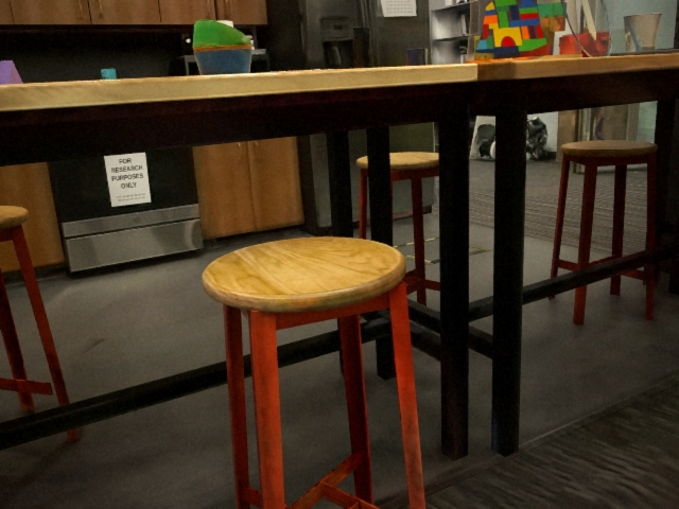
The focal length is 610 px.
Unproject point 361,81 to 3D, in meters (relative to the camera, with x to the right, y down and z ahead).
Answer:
(0.042, -0.332, 1.164)

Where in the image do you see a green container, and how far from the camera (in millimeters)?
(203, 38), 1167 millimeters

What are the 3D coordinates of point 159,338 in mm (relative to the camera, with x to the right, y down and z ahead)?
(-714, 335, 2417)

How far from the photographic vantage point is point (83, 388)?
2034mm

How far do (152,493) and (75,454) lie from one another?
0.32 metres

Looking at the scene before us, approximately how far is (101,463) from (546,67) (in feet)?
4.83

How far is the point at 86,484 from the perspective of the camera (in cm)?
153.1

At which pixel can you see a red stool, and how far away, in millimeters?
(298, 270), 952 millimeters

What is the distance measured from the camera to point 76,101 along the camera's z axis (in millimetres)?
927

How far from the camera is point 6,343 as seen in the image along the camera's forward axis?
182.7 cm

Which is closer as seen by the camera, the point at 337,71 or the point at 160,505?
the point at 337,71

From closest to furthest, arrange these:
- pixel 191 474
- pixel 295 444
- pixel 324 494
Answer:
1. pixel 324 494
2. pixel 191 474
3. pixel 295 444

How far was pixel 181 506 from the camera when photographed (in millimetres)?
1429

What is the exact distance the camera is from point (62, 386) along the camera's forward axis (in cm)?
168.5

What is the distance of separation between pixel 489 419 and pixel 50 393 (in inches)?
48.23

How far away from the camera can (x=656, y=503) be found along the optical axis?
1.35m

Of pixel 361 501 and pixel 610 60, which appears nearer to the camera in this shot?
pixel 361 501

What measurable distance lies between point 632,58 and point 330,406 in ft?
4.06

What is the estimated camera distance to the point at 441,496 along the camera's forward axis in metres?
1.41
